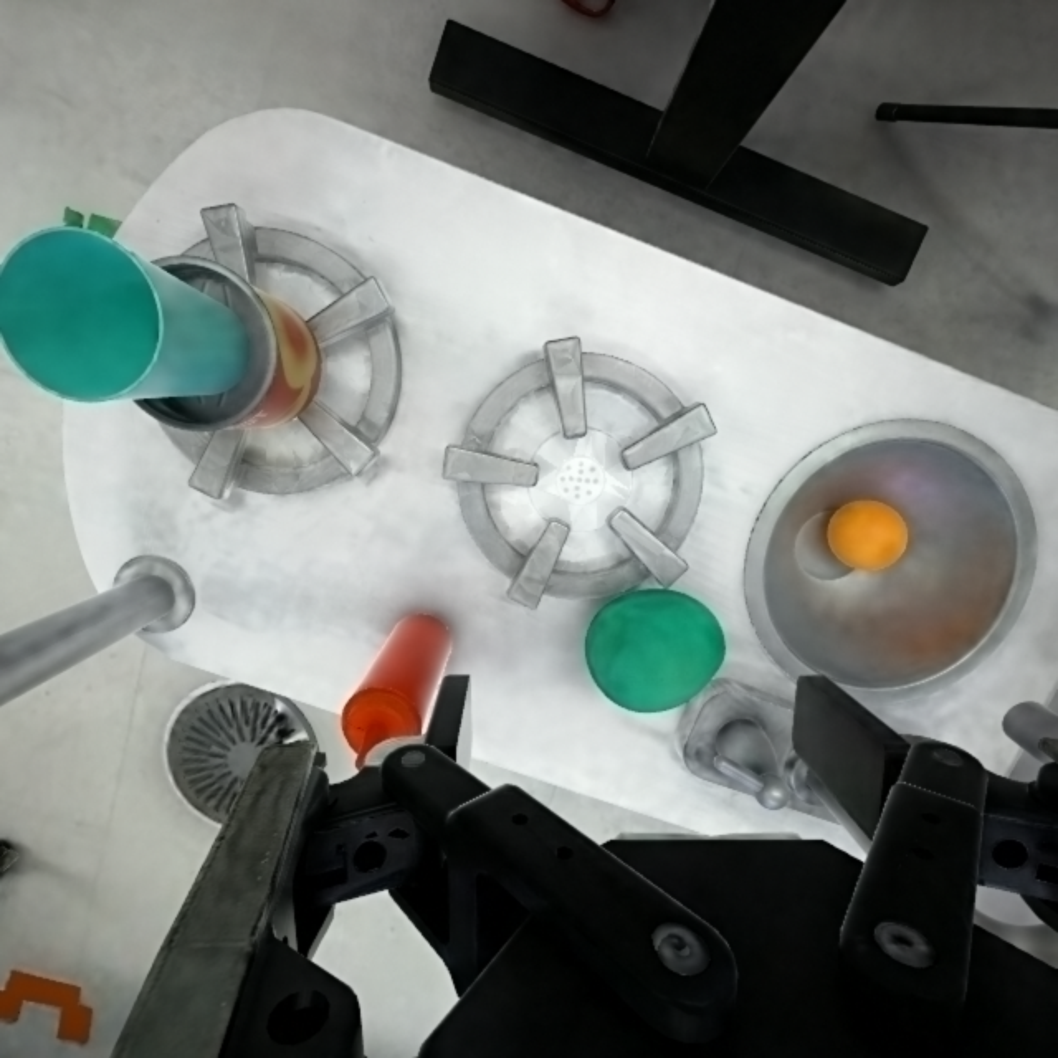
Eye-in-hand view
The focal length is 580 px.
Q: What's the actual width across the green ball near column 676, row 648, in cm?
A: Maybe 6.8 centimeters.
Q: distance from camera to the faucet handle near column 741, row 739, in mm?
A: It's roughly 310 millimeters from the lens.
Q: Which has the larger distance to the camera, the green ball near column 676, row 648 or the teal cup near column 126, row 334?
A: The more distant is the green ball.
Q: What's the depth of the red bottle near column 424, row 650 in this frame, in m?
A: It's roughly 0.286 meters from the lens.
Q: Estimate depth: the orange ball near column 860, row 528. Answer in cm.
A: I'd say 34.8 centimeters.
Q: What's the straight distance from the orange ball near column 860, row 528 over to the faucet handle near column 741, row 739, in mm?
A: Estimated: 147 millimeters.
